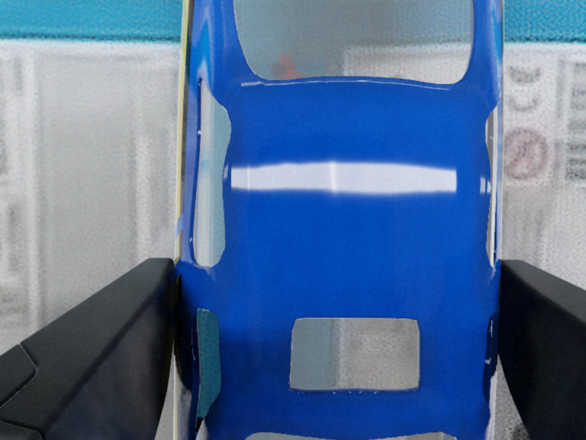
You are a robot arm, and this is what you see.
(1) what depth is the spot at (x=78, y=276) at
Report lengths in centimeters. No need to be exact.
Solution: Somewhere near 15 cm.
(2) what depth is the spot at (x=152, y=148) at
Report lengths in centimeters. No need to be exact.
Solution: Somewhere near 14 cm.
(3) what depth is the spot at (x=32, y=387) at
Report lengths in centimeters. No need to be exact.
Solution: Somewhere near 7 cm.
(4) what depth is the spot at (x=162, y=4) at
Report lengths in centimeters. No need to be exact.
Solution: Somewhere near 14 cm.
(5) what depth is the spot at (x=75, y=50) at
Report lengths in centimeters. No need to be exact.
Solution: Somewhere near 14 cm.
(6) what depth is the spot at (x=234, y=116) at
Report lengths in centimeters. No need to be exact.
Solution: Somewhere near 8 cm.
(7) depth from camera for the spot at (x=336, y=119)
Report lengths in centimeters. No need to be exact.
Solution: Around 8 cm.
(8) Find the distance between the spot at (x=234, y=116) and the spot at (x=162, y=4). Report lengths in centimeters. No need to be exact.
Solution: Roughly 7 cm.
